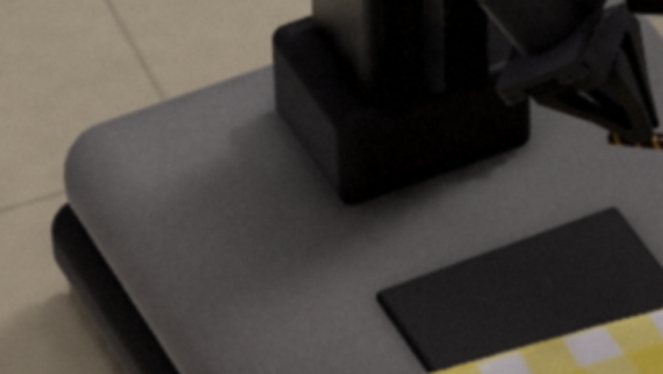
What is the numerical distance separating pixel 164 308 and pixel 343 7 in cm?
25.8

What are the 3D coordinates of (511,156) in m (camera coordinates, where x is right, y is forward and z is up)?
(0.135, 4.002, 0.023)

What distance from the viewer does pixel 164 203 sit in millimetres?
3976

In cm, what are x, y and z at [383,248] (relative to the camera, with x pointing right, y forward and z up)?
(3.8, 393.3, -4.6)

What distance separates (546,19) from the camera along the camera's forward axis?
3297mm

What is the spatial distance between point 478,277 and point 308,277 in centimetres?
12.5

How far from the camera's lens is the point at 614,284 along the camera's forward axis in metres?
3.889

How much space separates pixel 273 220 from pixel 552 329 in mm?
240

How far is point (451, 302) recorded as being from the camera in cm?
388.1

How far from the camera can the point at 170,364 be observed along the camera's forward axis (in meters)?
3.976

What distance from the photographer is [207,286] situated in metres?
3.912

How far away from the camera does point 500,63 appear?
3952mm

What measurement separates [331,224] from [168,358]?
6.28 inches

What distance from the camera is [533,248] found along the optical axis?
12.856 feet

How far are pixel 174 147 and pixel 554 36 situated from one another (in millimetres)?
764

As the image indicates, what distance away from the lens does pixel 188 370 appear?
390.1 centimetres

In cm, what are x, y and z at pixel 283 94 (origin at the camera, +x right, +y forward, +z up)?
(-3.6, 400.6, 7.0)
